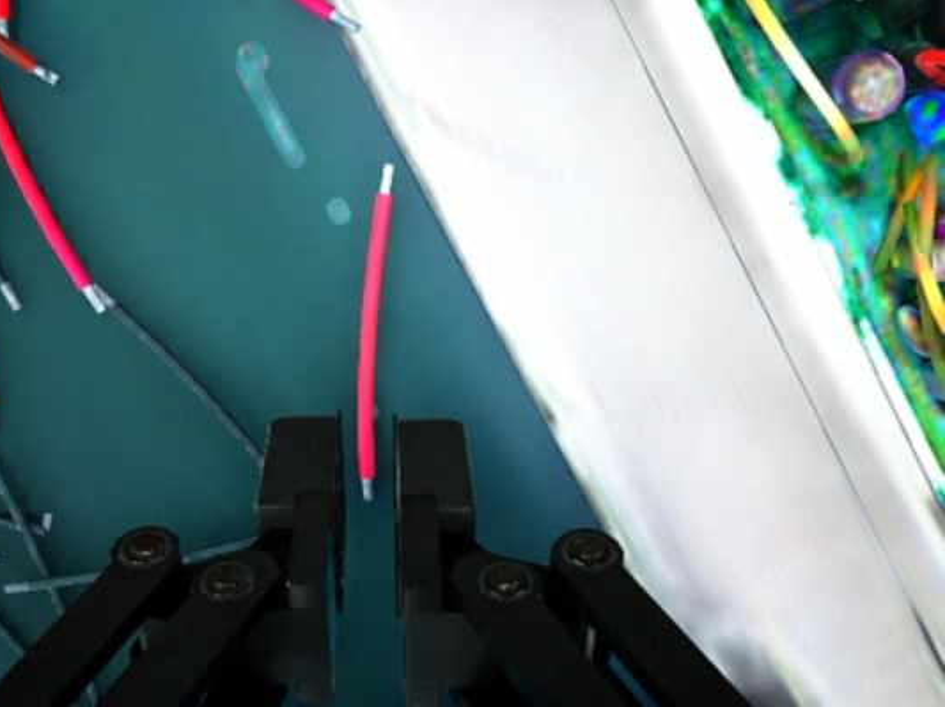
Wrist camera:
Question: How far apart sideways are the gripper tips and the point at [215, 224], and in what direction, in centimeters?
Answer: 2.3 cm left

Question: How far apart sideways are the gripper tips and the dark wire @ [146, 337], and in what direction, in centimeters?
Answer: 3.3 cm left

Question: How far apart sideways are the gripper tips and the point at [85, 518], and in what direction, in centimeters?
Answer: 4.4 cm left

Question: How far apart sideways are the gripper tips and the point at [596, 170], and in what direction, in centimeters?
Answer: 3.5 cm right

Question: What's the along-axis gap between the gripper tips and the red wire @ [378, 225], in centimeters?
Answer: 3.4 cm

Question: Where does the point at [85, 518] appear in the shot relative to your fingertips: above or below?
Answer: below

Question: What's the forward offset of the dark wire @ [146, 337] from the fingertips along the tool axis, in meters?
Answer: 0.027 m

